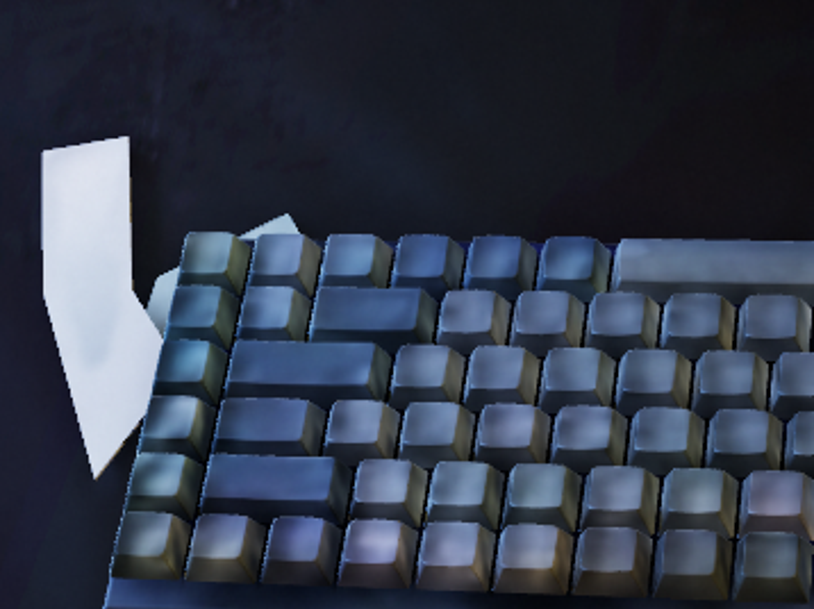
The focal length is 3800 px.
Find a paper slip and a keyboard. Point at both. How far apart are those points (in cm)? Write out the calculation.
Paper slip: at (78, 196), depth ≈ 104.9 cm
Keyboard: at (562, 398), depth ≈ 93.9 cm
Difference in the image plane ≈ 13.2 cm
Depth difference = 104.9 - 93.9 = 11.0 cm
Distance = sqrt(difference in the image plane^2 + depth difference^2) = sqrt(13.2^2 + 11.0^2) = 17.2 cm
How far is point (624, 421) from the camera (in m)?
0.934
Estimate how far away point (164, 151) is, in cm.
105.5
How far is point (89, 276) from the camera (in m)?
1.033
